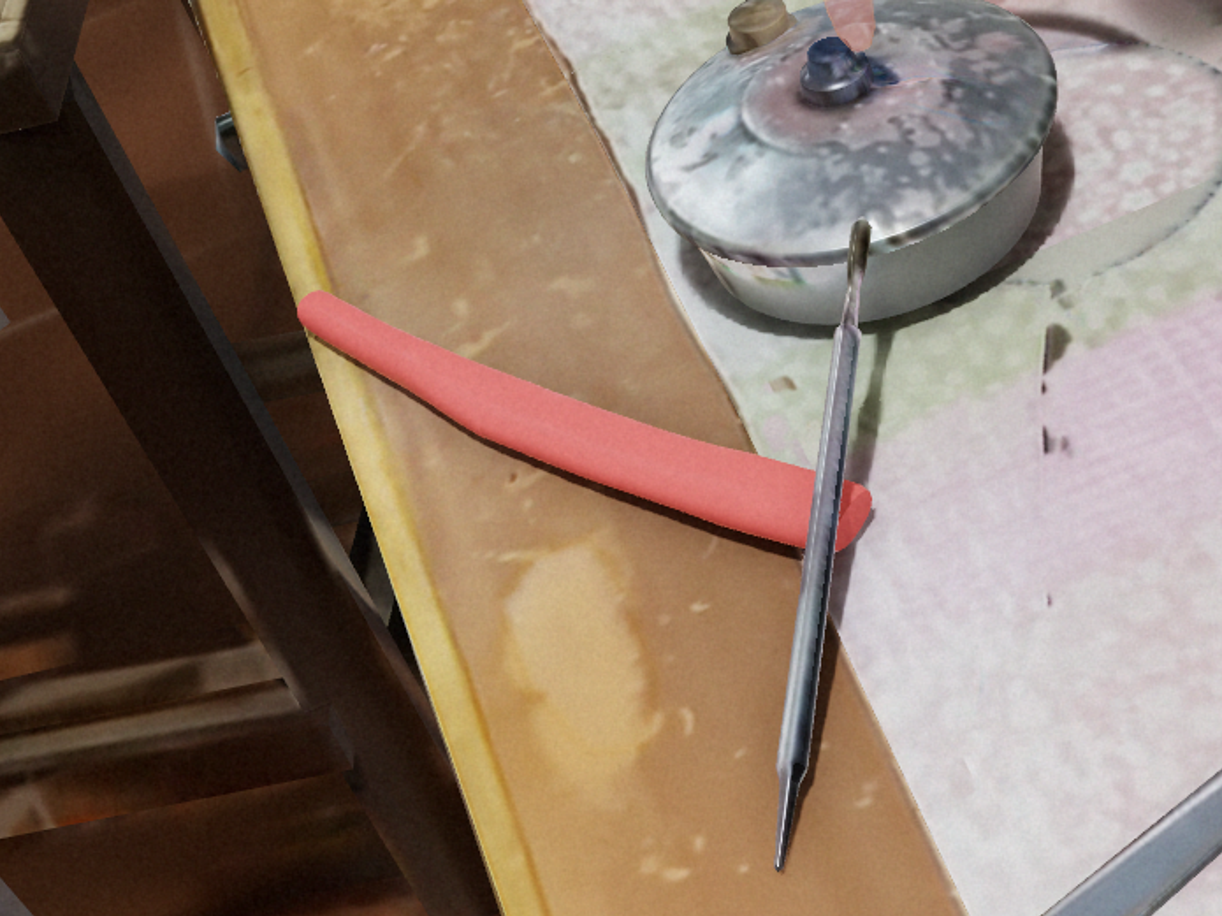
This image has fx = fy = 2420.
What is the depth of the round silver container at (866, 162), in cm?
53.3
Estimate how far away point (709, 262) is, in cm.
53.0
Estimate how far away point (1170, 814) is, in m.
0.41
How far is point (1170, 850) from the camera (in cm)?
40.8
